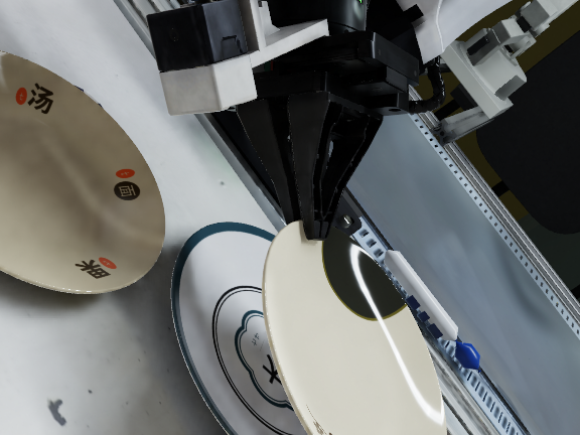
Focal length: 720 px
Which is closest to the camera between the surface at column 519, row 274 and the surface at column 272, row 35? surface at column 272, row 35
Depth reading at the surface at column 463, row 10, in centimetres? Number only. 50.6
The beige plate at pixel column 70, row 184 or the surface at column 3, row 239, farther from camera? beige plate at pixel column 70, row 184
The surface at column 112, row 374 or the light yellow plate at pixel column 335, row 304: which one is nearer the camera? surface at column 112, row 374
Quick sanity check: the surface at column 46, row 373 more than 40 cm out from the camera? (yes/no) No
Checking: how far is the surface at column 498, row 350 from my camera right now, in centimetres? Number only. 70.7
